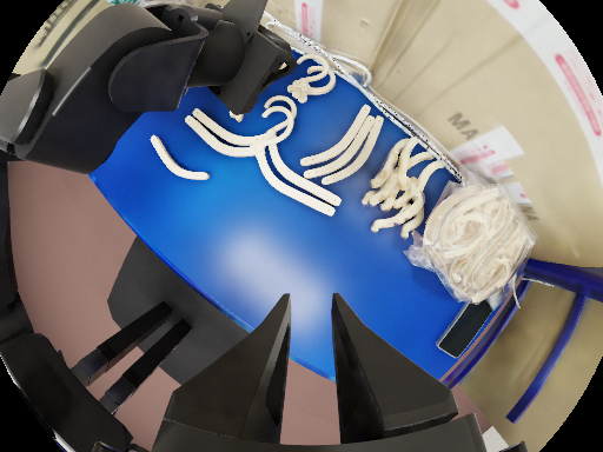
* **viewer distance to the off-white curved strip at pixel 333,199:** 28.3 centimeters
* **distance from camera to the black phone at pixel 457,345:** 29.8 centimeters
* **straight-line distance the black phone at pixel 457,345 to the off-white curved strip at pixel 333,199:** 34.5 centimeters
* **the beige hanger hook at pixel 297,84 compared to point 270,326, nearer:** Point 270,326
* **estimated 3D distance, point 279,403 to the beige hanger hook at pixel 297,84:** 32.0 centimeters
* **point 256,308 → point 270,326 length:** 25.6 centimeters
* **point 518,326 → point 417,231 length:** 38.6 centimeters
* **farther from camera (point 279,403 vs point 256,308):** Point 256,308
